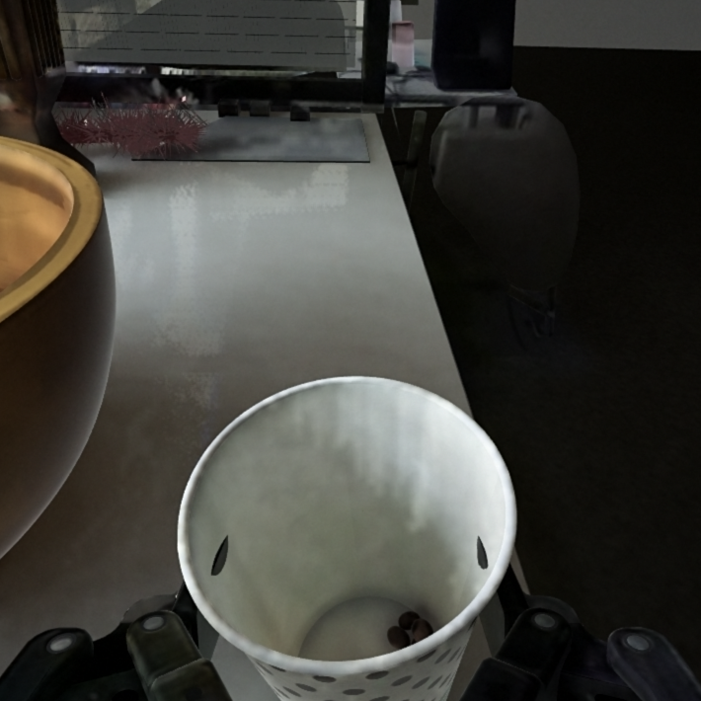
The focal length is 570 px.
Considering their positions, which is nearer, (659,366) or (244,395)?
(244,395)

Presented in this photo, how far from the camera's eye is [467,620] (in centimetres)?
12.3

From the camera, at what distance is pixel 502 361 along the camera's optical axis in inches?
69.55

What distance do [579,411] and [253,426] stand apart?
1.571m

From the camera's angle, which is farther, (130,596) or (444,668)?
(130,596)

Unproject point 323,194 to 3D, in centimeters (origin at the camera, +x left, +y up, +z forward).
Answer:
(3.0, 17.6, 64.3)

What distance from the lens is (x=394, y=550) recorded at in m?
0.224

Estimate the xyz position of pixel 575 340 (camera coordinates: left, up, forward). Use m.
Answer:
(-0.735, 0.035, 1.869)

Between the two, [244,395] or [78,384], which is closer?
[78,384]

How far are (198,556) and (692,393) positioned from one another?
1.840 meters

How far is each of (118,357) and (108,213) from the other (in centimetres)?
25.3

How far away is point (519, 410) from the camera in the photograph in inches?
62.68

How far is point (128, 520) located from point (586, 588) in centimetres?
113.0

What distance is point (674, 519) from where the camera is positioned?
1.308 meters

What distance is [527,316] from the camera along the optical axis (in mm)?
1977

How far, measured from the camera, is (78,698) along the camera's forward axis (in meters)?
0.126

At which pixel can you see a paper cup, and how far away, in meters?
[307,505], 0.208 meters

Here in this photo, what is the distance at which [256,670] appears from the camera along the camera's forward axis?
235mm

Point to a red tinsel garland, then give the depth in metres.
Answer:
(77, 133), 0.701 metres
